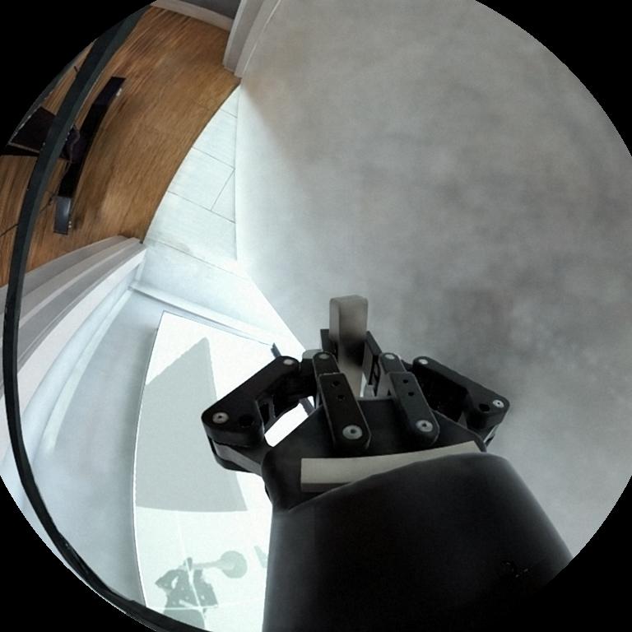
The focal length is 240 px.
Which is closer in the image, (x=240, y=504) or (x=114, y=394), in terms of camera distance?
(x=240, y=504)

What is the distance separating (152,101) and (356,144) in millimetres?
1025

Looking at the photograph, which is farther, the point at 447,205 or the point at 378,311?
the point at 378,311

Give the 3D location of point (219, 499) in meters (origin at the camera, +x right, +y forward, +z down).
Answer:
(-0.131, 0.247, 0.248)

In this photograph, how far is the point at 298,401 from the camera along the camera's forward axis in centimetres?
12.4

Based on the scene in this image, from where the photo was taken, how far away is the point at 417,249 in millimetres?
154

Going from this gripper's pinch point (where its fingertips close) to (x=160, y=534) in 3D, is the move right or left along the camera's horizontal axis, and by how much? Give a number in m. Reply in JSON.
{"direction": "left", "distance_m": 0.193}

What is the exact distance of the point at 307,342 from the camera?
0.377 m

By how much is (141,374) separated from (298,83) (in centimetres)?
64.9

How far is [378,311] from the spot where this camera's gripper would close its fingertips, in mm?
54

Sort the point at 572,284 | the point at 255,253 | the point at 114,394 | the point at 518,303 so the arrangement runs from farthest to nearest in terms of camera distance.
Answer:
the point at 255,253 > the point at 114,394 > the point at 518,303 > the point at 572,284

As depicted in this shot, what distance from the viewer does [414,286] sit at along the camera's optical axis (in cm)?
16.4

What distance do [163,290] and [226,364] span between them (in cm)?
56.5

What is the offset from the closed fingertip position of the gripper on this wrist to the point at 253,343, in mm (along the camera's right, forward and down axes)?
(-229, 628, 73)

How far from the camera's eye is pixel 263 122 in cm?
41.6

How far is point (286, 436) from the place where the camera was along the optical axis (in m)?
0.078

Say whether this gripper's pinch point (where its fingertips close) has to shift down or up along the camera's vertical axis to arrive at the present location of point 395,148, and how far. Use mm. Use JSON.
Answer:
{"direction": "up", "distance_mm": 144}

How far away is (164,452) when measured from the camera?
265mm

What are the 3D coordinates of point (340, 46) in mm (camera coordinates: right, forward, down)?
(27, 148, -296)

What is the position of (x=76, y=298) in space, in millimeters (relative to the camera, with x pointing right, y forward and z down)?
(-408, 273, -30)

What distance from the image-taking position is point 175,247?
0.850 m

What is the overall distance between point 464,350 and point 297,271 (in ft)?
0.914

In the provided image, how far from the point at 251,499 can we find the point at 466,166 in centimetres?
42.7

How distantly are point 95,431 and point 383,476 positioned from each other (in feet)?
1.537

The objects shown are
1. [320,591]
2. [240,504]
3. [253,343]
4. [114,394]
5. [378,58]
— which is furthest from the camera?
[253,343]

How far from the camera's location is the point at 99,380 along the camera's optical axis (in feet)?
1.139

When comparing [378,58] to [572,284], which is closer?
[572,284]
